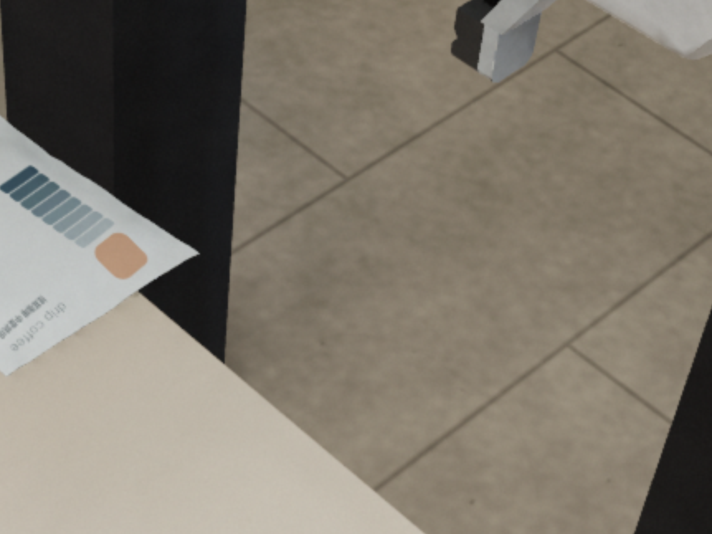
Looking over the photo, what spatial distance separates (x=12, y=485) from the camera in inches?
26.46

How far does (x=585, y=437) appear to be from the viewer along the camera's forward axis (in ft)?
6.120

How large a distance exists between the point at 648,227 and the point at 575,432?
1.051 feet

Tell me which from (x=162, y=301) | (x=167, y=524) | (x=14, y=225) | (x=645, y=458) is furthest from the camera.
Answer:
(x=645, y=458)

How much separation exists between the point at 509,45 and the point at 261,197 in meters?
1.581

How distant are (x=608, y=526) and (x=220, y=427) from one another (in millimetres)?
1145

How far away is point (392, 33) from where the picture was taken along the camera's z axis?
7.488 feet

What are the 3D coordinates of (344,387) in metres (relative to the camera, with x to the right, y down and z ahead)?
(-0.012, 0.122, 1.881)

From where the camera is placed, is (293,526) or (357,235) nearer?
(293,526)

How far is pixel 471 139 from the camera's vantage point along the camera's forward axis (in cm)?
216.1

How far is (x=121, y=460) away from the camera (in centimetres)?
68.5

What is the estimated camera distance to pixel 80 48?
145.6 cm

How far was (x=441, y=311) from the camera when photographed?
196.7 centimetres

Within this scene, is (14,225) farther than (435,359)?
No

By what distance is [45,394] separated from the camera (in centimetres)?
70.3

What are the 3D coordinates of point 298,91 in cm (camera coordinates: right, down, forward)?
(-6.8, -20.4, 219.2)

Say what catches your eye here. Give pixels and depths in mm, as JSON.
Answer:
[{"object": "white packet", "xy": [9, 204], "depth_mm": 762}]

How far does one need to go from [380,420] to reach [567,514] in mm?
208
